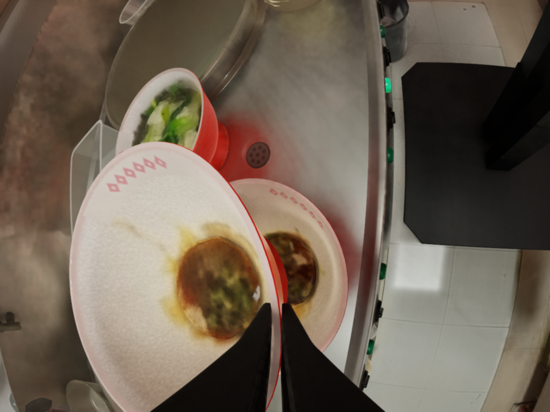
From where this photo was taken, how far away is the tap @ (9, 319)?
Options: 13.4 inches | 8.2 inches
13.4 inches

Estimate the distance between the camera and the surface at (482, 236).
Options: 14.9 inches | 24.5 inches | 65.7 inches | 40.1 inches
24.5 inches

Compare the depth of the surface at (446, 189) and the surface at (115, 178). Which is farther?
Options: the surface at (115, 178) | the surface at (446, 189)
the surface at (446, 189)

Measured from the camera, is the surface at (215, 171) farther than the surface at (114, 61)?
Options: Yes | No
No

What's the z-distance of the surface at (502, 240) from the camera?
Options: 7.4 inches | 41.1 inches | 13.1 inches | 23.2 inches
23.2 inches

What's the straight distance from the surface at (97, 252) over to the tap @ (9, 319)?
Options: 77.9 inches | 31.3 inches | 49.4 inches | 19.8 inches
19.8 inches

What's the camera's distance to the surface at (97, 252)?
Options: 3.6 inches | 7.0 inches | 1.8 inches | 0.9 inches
7.0 inches

